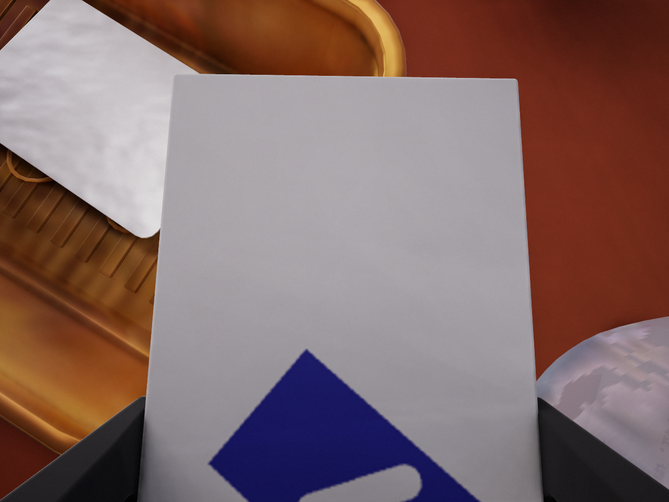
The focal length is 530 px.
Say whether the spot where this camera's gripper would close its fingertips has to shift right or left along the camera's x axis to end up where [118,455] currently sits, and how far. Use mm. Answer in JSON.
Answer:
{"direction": "left", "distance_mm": 30}

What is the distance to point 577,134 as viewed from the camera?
18.8 centimetres

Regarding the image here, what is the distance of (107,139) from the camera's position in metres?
0.176

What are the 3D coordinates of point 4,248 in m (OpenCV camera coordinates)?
(-0.111, -0.001, 0.179)

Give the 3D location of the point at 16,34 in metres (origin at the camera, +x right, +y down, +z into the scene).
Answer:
(-0.111, -0.076, 0.186)

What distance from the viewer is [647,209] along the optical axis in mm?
183

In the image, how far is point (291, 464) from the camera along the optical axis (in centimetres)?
7.9

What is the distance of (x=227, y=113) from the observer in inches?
3.56

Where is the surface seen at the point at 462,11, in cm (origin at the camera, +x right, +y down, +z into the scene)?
(4.8, -8.9, 19.8)

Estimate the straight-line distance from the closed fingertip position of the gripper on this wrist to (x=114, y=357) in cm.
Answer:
9.9

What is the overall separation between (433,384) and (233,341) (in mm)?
31

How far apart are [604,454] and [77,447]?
6.8 centimetres

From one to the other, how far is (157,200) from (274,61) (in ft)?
0.195

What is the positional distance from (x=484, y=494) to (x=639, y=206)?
14.3 centimetres

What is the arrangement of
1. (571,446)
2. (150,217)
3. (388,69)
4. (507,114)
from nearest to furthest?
(571,446) < (507,114) < (388,69) < (150,217)

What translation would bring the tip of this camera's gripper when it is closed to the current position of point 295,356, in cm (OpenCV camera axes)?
(-0.7, -1.3, -0.9)

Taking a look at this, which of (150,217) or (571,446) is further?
(150,217)

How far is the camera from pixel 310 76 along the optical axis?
9.2 centimetres

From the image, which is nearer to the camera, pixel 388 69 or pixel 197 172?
pixel 197 172

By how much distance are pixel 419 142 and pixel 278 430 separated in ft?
0.169

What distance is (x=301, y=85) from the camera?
9.1cm

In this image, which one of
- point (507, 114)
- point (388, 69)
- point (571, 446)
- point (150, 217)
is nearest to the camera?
point (571, 446)

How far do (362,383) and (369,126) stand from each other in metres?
0.042

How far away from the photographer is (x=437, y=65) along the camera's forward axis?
0.193 metres

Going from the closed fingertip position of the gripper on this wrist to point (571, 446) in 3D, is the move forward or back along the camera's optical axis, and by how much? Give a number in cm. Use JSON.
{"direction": "back", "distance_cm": 2.1}

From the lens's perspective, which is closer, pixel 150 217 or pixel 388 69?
pixel 388 69

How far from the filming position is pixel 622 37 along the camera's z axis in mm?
195
